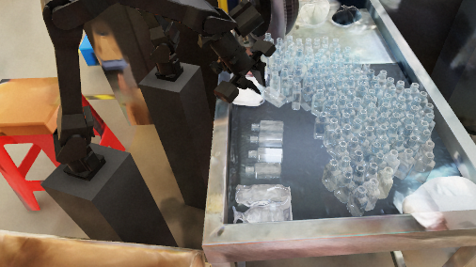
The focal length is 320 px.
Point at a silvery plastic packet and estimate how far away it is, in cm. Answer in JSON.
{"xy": [272, 192], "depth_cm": 67.1}
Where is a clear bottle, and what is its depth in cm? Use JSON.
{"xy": [265, 94], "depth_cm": 81.6}
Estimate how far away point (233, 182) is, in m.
0.721
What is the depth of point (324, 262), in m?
1.293
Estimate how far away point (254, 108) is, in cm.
89.4
